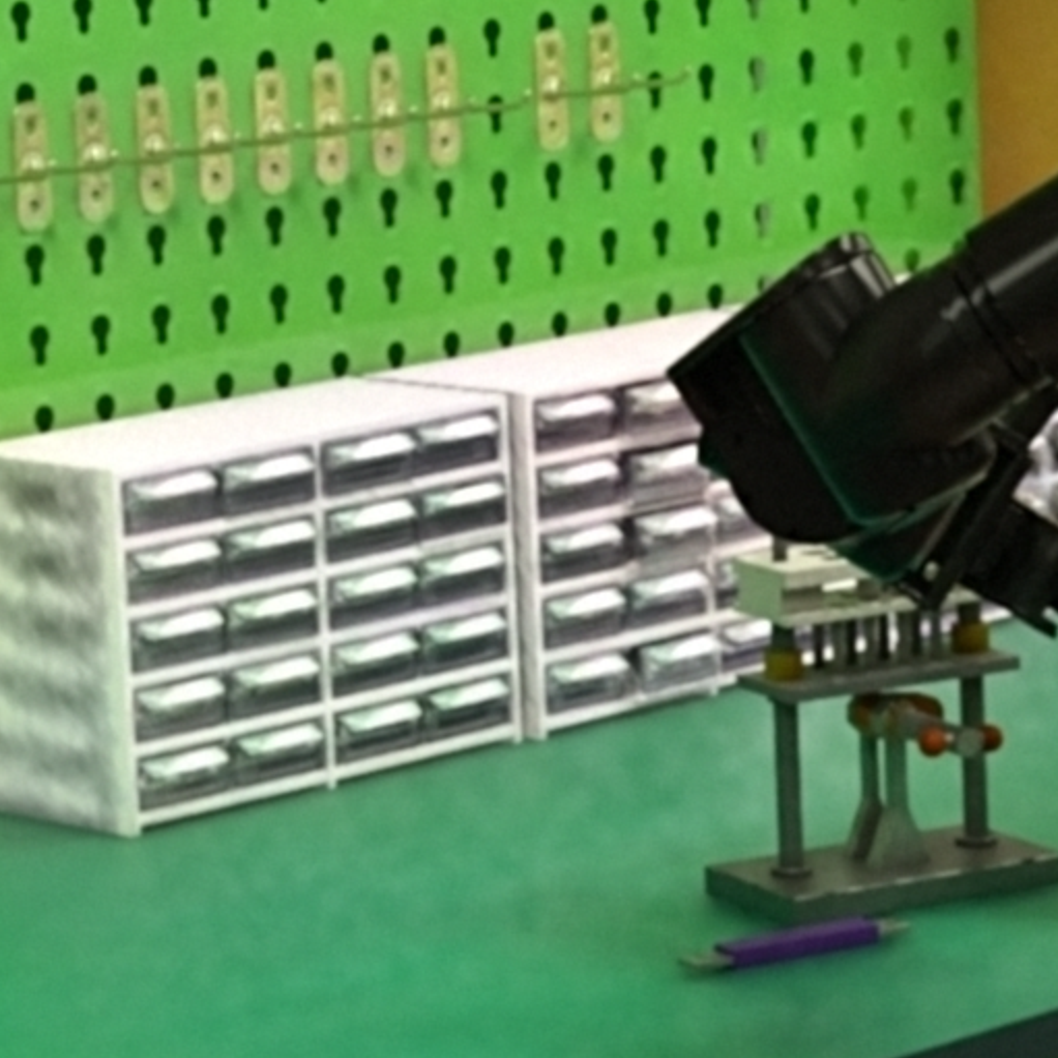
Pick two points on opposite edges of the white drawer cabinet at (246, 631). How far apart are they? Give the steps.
True span ≈ 25.6 cm
Edge pixels: (204, 404), (277, 792)
Apparent span = √((277 − 204)² + (792 − 404)²) = 395 px
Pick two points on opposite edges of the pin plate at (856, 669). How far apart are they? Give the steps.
True span ≈ 14.6 cm
Edge pixels: (735, 674), (989, 635)
Apparent span = √((989 − 735)² + (674 − 635)²) = 257 px
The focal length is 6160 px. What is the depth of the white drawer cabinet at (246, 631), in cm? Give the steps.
Distance = focal length × true span / apparent span = 6160 × 25.6 / 395 = 399.2 cm
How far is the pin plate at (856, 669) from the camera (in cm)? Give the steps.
Distance = focal length × true span / apparent span = 6160 × 14.6 / 257 = 349.9 cm
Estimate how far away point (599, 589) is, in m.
3.928
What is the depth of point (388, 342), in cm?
399.9
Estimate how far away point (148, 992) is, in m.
3.306
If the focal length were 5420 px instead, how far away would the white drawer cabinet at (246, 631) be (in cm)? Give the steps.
Distance = focal length × true span / apparent span = 5420 × 25.6 / 395 = 351.3 cm
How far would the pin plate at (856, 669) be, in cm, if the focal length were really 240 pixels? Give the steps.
Distance = focal length × true span / apparent span = 240 × 14.6 / 257 = 13.6 cm
